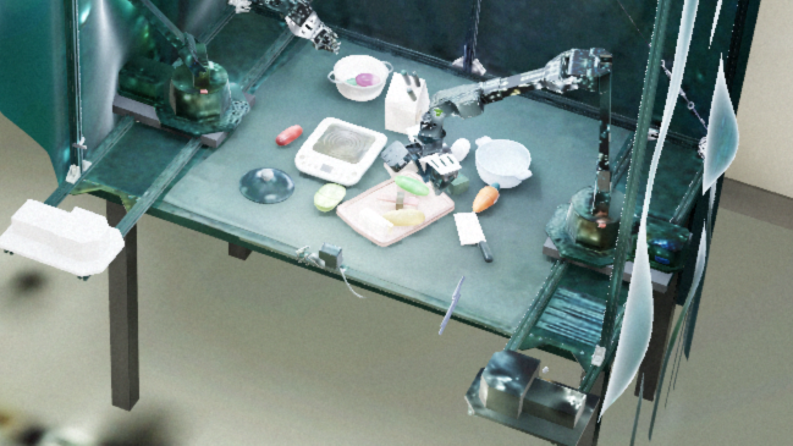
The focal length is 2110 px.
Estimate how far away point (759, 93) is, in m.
5.550
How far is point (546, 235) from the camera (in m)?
4.434
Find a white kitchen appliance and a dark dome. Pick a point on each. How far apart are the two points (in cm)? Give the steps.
White kitchen appliance: at (332, 141), depth ≈ 462.0 cm
Dark dome: at (257, 182), depth ≈ 451.6 cm
Gap across the image ≈ 18.1 cm
Depth gap = 462.0 - 451.6 = 10.4 cm
Total distance = √(gap across the image² + depth gap²) = √(18.1² + 10.4²) = 20.9 cm
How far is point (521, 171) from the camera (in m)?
4.635
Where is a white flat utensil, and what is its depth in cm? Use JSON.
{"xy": [466, 229], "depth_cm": 447.0}
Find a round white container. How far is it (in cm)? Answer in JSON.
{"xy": [345, 65], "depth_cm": 483.9}
